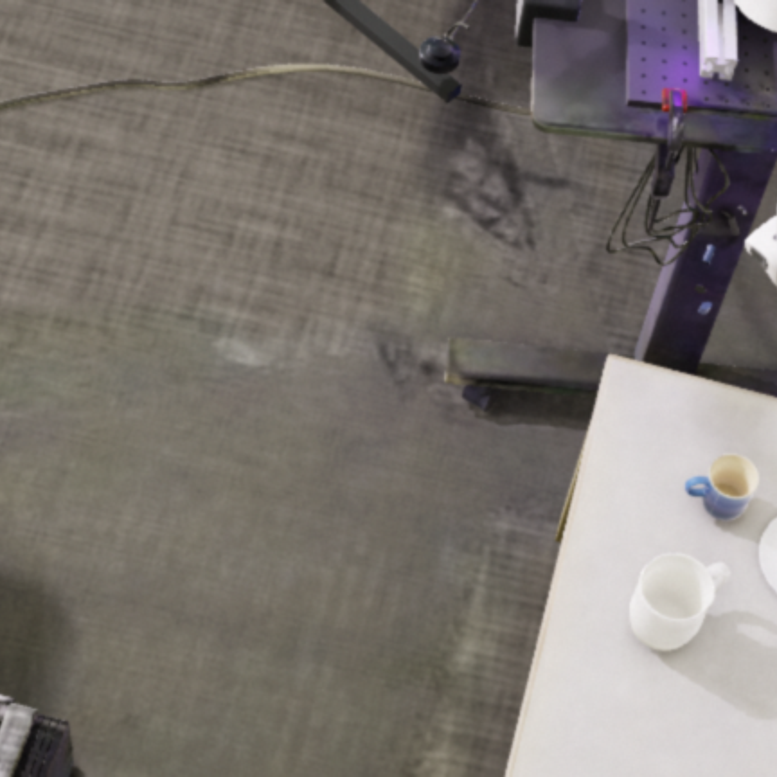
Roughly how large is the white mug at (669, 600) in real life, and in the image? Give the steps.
Real span ≈ 11.5 cm
Opposite edges: (645, 643), (694, 558)
Span in the image = √((694 - 645)² + (643 - 558)²) = 98 px
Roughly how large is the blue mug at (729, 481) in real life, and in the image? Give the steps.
Real span ≈ 8.4 cm
Opposite edges: (703, 509), (751, 460)
Span in the image = √((751 - 703)² + (509 - 460)²) = 69 px
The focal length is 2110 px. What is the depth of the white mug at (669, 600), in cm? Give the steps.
Depth = focal length · real span / span in the image = 2110 · 11.5 / 98 = 247.6 cm
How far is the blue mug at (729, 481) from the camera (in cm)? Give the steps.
Depth = focal length · real span / span in the image = 2110 · 8.4 / 69 = 256.9 cm
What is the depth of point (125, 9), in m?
3.380
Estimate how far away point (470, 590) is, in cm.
294.9
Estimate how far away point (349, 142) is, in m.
3.320
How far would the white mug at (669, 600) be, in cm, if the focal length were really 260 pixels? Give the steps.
Depth = focal length · real span / span in the image = 260 · 11.5 / 98 = 30.5 cm
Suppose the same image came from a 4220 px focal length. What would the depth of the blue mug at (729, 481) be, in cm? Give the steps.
Depth = focal length · real span / span in the image = 4220 · 8.4 / 69 = 513.7 cm
